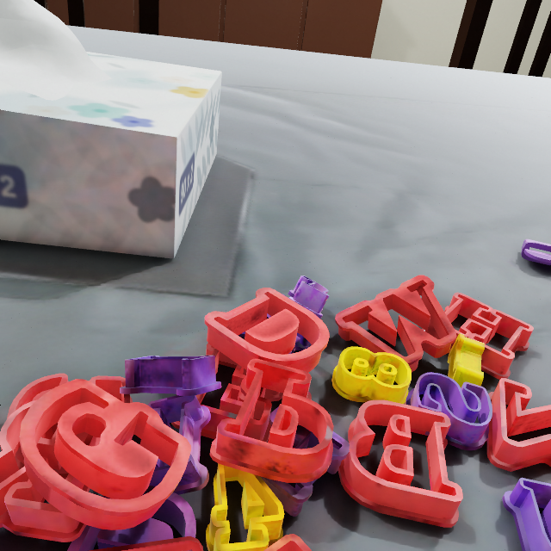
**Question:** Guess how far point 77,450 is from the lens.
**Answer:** 0.105 metres

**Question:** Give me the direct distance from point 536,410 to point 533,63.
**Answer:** 1.093 metres

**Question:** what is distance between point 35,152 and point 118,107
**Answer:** 0.042 metres

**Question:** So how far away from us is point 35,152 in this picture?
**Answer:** 0.203 metres

